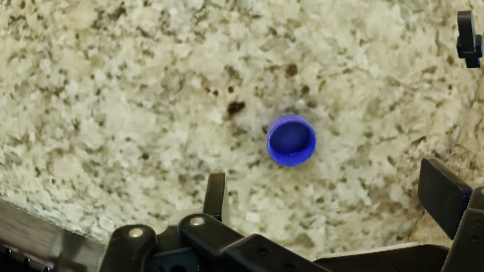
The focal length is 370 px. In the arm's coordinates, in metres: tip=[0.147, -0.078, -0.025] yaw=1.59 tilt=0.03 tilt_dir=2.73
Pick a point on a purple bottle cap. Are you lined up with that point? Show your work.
Purple bottle cap: pixel (288, 151)
Going straight down, the gripper lands at: (301, 132)
Offset right in the image ≈ -0.008 m
Offset up in the image ≈ -0.012 m
Image right, in the arm's axes = (cos(yaw), sin(yaw)) = (cos(1.59), sin(1.59)) = (-0.019, 1.000)
Image up, in the arm's axes = (-sin(yaw), cos(yaw)) = (-1.000, -0.019)
Move = offset right × image right + offset up × image up = -0.008 × (-0.019, 1.000) + (-0.012) × (-1.000, -0.019) = (0.012, -0.008) m
Target = tip + move = (0.147, -0.078) + (0.012, -0.008) = (0.159, -0.086) m
Length of the move = √(0.012² + (-0.008)²) = 0.014 m
Lined up (within 0.02 m)? 0.014 < 0.02, so yes
